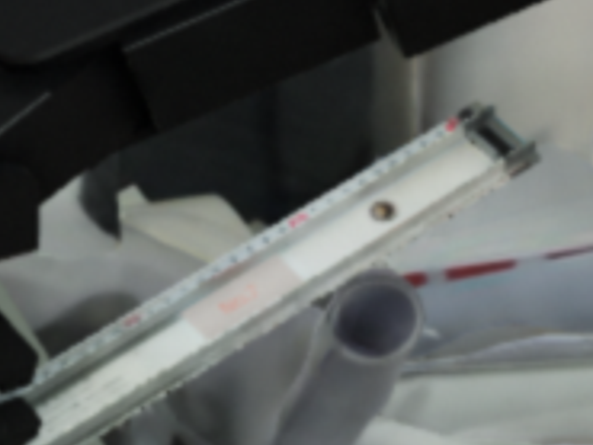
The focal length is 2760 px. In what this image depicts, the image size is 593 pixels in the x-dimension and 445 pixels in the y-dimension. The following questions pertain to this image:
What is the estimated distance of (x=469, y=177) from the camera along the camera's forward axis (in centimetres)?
138.4

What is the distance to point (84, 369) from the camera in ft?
4.298

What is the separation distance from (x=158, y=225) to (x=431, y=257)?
0.202 meters

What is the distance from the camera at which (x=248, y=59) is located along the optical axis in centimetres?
112.2

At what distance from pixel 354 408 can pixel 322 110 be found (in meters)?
0.474

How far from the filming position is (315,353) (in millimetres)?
1533

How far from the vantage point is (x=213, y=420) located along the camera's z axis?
5.443 ft

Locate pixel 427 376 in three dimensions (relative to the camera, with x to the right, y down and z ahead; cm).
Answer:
(8.6, 10.1, 180.6)

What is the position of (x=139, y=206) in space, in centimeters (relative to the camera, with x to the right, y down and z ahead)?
(-10.9, -1.1, 191.7)

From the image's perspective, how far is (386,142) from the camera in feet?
6.707

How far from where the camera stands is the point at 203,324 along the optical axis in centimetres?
132.6

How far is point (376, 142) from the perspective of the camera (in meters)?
2.038

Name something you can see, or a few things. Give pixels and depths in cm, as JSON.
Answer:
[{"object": "long silver metal ruler", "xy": [181, 334], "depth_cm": 132.3}]
